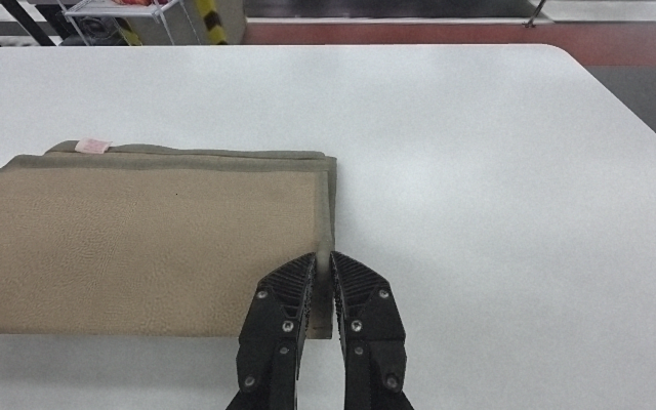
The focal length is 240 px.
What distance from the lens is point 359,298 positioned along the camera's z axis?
0.121 m

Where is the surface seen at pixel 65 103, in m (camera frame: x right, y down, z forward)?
(-0.403, -0.156, 0.362)

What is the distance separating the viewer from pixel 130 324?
6.46 inches

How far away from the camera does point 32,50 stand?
446 millimetres

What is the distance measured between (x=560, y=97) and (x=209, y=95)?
554 mm

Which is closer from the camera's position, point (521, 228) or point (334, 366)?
point (334, 366)

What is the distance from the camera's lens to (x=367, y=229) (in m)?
0.250

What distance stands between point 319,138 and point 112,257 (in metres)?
0.247

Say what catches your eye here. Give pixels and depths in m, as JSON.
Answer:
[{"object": "rack", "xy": [152, 13], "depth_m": 1.337}]

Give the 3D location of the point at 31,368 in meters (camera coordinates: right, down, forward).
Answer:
(-0.233, 0.128, 0.185)

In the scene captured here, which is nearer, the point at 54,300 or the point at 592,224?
the point at 54,300

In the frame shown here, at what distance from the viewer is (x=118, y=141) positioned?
318 millimetres

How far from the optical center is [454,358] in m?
0.190

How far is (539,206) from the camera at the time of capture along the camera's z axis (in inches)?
10.48

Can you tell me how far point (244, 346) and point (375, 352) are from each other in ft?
0.170

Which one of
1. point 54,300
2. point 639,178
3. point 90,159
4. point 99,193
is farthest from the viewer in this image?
point 639,178

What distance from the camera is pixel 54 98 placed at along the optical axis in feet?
1.207

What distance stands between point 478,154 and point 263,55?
1.316 ft
